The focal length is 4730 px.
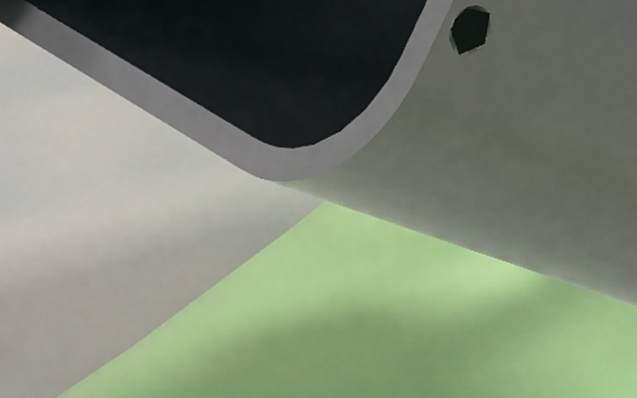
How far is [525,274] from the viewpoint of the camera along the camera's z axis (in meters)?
0.691

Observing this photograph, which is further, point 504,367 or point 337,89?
point 504,367

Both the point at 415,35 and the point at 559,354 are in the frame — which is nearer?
the point at 415,35

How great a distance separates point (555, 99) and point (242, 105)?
34mm

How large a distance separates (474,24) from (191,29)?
40mm

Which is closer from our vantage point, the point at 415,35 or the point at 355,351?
the point at 415,35

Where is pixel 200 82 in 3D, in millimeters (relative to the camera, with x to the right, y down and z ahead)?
(-13, -13, 512)

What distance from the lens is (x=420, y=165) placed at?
0.496 m

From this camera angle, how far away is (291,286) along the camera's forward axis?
69.6cm

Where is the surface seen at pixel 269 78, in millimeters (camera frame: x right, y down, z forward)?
(-5, -13, 504)

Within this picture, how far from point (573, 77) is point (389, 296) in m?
0.192

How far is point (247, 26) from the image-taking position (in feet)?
1.671

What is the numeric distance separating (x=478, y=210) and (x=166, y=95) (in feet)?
0.122

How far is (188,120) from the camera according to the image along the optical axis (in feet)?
1.680

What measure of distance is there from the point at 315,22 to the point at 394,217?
2.3cm

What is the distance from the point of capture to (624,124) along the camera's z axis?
19.99 inches

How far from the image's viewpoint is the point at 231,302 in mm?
693

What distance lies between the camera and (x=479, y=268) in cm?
69.5

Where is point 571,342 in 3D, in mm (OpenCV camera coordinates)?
(36, 20, 673)

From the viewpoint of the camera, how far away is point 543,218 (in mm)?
510
